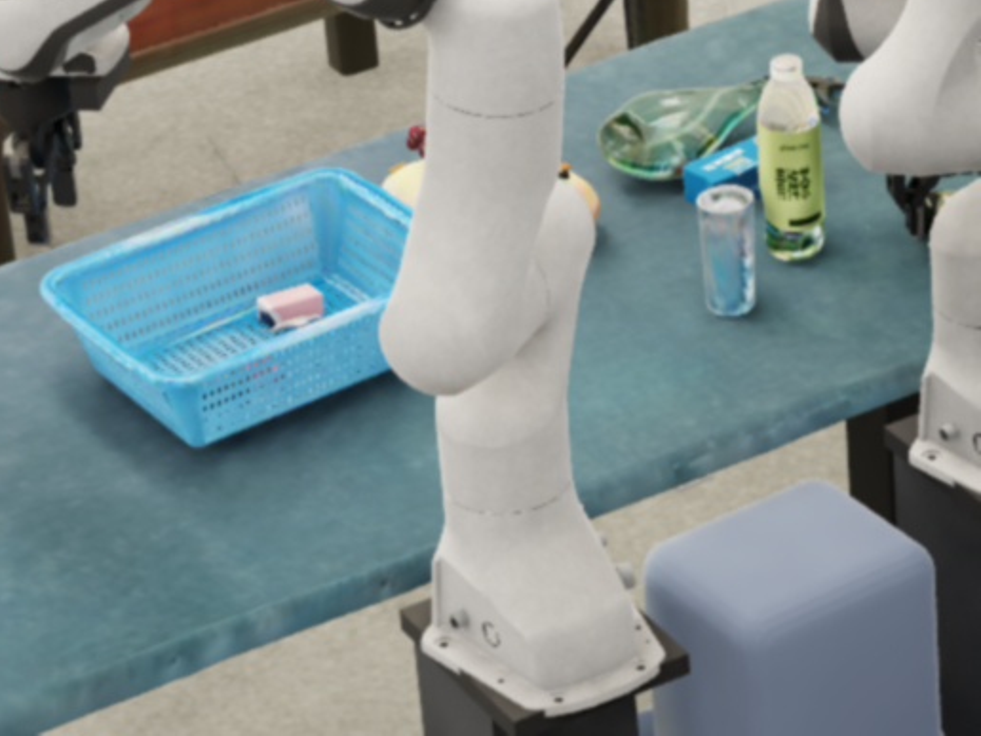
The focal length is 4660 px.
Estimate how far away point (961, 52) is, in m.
3.96
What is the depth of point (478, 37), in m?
3.67
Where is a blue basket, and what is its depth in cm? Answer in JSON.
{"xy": [331, 185], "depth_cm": 454.5}
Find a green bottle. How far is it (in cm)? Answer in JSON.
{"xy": [788, 170], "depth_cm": 446.6}
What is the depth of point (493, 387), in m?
3.88
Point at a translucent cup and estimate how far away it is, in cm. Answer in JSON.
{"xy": [727, 234], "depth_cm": 439.2}
